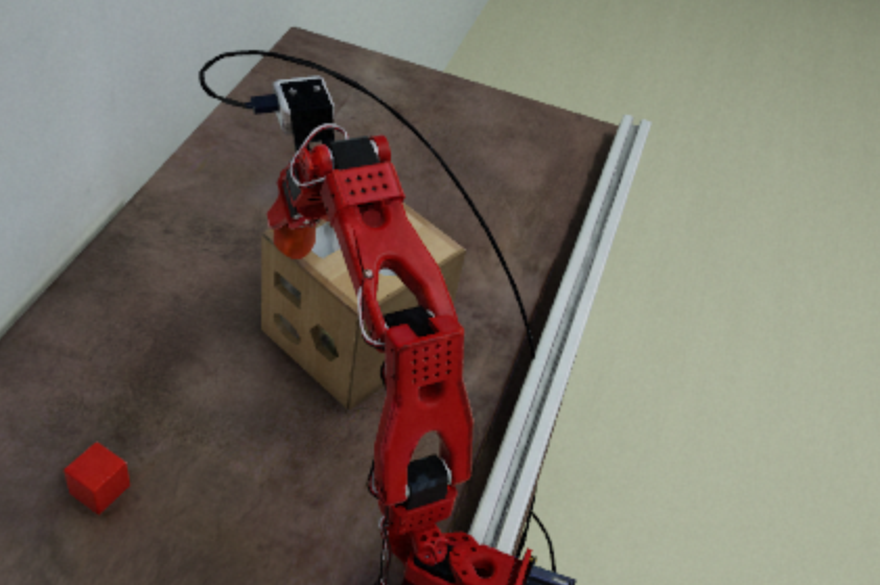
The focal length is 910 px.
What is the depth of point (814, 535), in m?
1.733
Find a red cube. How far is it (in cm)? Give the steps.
Pixel: (105, 475)
Endpoints: (75, 499), (116, 457)
Apparent size = √((116 - 75)² + (499 - 457)²) = 59 px
Real size ≈ 5.3 cm
Depth = focal length · real size / apparent size = 910 · 5.3 / 59 = 81.7 cm
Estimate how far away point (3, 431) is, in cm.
83.1
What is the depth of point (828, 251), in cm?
232.6
